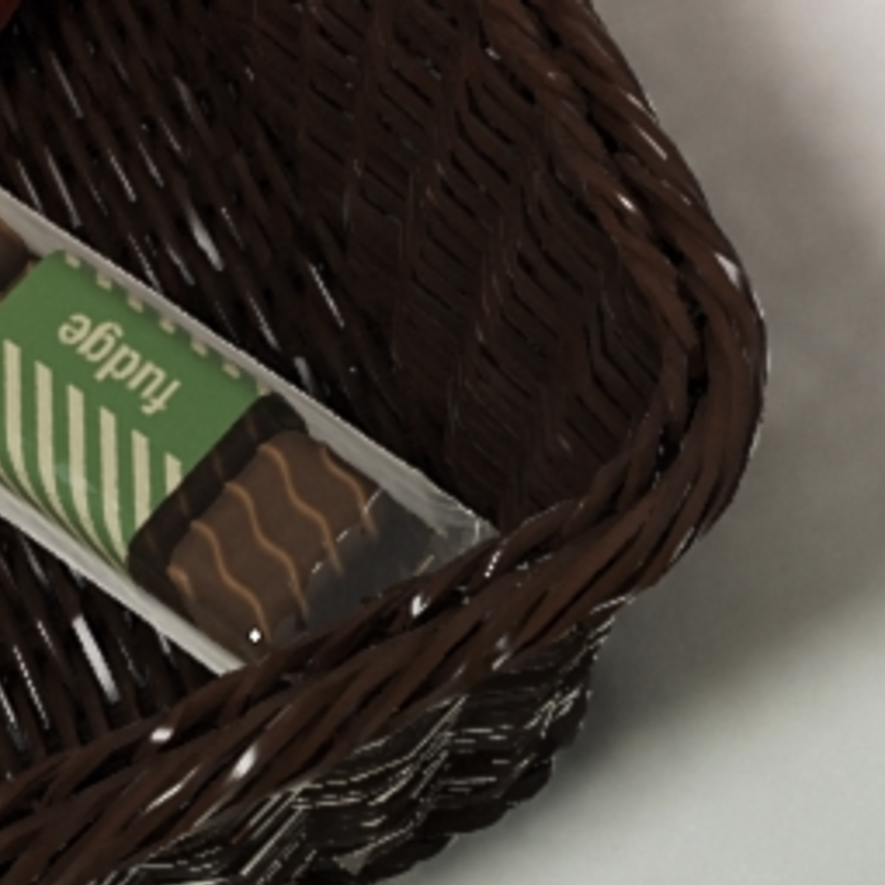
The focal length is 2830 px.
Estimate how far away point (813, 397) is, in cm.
48.4
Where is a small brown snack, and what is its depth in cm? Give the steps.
Pixel: (15, 393)
Edges: (39, 540), (189, 316)
Apparent span = √((189 - 39)² + (540 - 316)²) = 270 px
Physical span ≈ 4.3 cm
Distance from the camera = focal length · physical span / apparent span = 2830 · 4.3 / 270 = 45.1 cm
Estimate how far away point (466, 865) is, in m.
0.454
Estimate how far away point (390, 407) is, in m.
0.476
